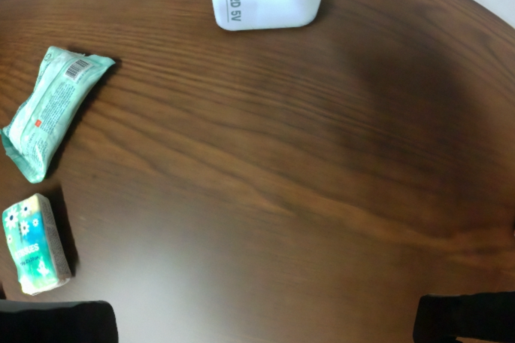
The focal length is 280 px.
Operator: how far left right up down to get on the spot at pixel x=131, y=155
[centimeters] A rough figure will do. Count right and up as positive.
Robot: -10, 6
Operator: Please state the horizontal and vertical adjustment that aligns the gripper's axis with the spot at pixel x=0, y=198. [centimeters] A rough figure will do. Positive means right and up.
Robot: -26, 2
Operator: In the approach direction, what's the distance between the fingertips and the spot at pixel x=337, y=299 (centimeters)? A rough figure will do.
Robot: 12
Operator: What distance along the pointing axis separates the jaws from the spot at pixel x=0, y=198 (centimeters)? A rough figure will do.
Robot: 13
Operator: aligned with the spot at pixel x=337, y=299 within 4 centimeters? Return a boolean.
Robot: false
Operator: Suppose you drive the end effector forward by 10 centimeters. Would you still come up short of the spot at pixel x=131, y=155? Return a boolean.
Robot: true
